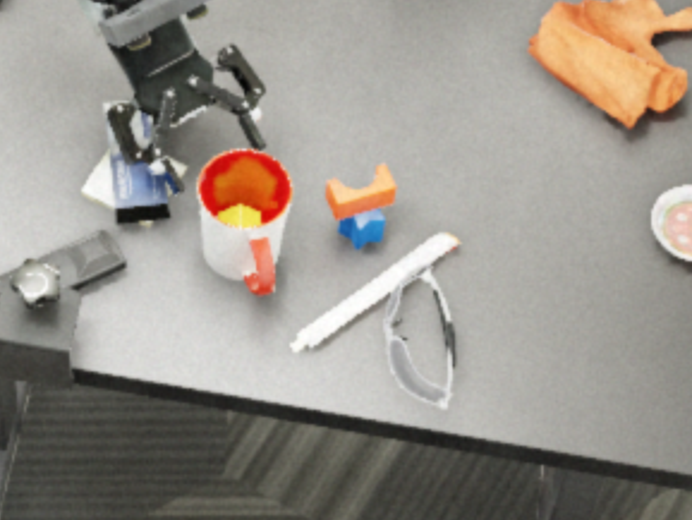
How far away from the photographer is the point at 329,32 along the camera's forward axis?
7.961 feet

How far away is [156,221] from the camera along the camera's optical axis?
2295 millimetres

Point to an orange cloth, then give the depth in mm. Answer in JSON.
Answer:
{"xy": [633, 70], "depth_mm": 2387}

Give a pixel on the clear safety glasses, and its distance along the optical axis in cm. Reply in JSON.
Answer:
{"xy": [413, 384], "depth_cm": 220.1}

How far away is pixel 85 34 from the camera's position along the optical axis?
7.887 feet

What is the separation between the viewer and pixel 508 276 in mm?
2292

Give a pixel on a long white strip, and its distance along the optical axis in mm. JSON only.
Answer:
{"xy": [314, 336], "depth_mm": 2234}

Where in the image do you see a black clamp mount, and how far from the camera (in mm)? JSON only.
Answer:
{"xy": [29, 346], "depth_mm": 2166}

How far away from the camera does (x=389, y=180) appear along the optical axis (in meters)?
2.255

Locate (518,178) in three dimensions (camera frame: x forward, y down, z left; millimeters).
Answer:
(2351, -81, -170)

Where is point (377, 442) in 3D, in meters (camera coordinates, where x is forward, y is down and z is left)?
(3.135, 0.241, -0.040)

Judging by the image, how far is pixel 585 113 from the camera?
239.6cm

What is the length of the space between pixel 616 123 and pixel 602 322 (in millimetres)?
232

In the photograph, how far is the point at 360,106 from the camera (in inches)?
93.77

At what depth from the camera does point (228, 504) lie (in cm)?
307.2

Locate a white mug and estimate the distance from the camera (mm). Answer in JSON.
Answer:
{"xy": [252, 262], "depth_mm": 2235}
